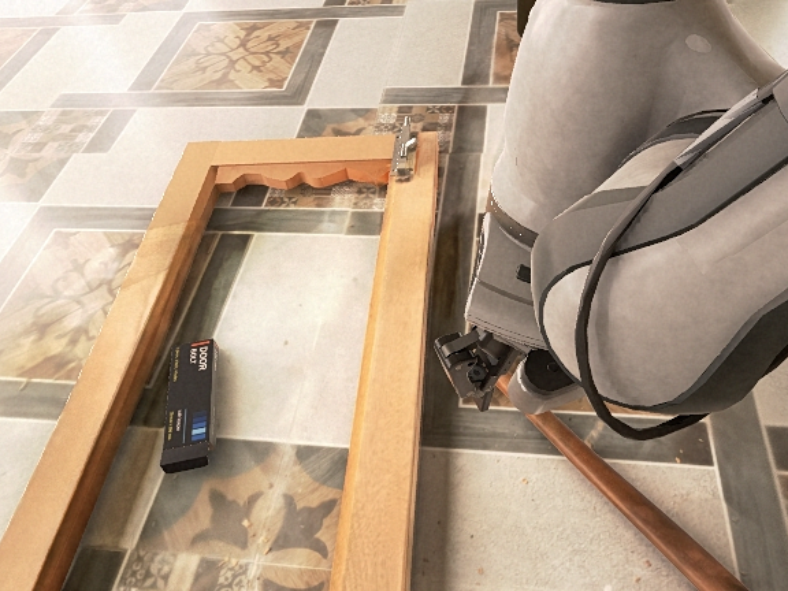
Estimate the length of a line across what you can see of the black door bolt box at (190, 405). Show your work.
Real size ≈ 5.3 cm
Edge pixels: (166, 403), (217, 408)
Size in the image = √((217 − 166)² + (408 − 403)²) = 51 px
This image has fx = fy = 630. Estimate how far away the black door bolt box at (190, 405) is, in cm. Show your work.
Distance = focal length × real size ÷ size in the image = 630 × 5.3 ÷ 51 = 65.5 cm
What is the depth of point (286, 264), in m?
0.822
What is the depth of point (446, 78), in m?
1.071
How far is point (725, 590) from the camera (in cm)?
51.1
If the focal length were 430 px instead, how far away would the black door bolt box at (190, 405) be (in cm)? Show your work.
Distance = focal length × real size ÷ size in the image = 430 × 5.3 ÷ 51 = 44.7 cm
